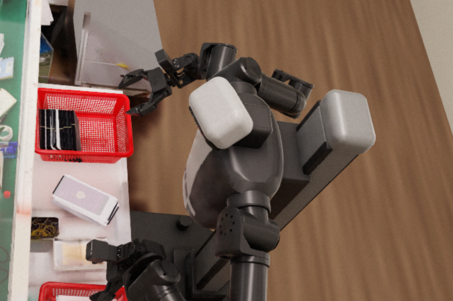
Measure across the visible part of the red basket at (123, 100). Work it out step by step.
Physical span ≈ 24.2 cm
Edges: (83, 162), (87, 91)
Apparent span = √((87 − 83)² + (162 − 91)²) = 71 px
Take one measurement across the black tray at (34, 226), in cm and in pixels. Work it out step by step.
Physical span ≈ 6.6 cm
Edges: (45, 217), (45, 239)
Apparent span = 239 − 217 = 22 px
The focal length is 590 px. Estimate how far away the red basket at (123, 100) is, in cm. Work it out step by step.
Distance from the camera = focal length × physical span ÷ apparent span = 590 × 24.2 ÷ 71 = 201.1 cm
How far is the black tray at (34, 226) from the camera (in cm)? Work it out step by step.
Distance from the camera = focal length × physical span ÷ apparent span = 590 × 6.6 ÷ 22 = 177.0 cm
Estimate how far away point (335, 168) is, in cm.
147.0
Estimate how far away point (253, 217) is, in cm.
135.3
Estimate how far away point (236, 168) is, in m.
1.386
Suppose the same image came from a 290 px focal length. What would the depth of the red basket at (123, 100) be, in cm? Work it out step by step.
Distance from the camera = focal length × physical span ÷ apparent span = 290 × 24.2 ÷ 71 = 98.8 cm
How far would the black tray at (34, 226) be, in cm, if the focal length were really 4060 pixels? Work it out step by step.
Distance from the camera = focal length × physical span ÷ apparent span = 4060 × 6.6 ÷ 22 = 1218.0 cm
